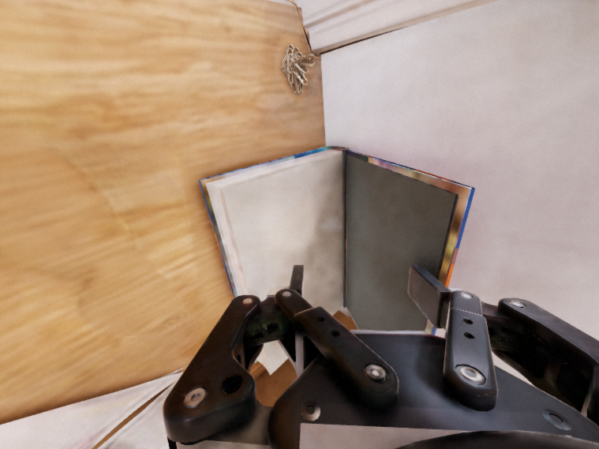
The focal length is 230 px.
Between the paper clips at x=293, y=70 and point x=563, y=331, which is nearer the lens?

point x=563, y=331

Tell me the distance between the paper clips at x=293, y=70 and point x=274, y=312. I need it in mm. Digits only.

210

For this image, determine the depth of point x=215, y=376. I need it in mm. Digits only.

68

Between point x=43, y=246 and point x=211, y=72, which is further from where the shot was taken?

point x=211, y=72

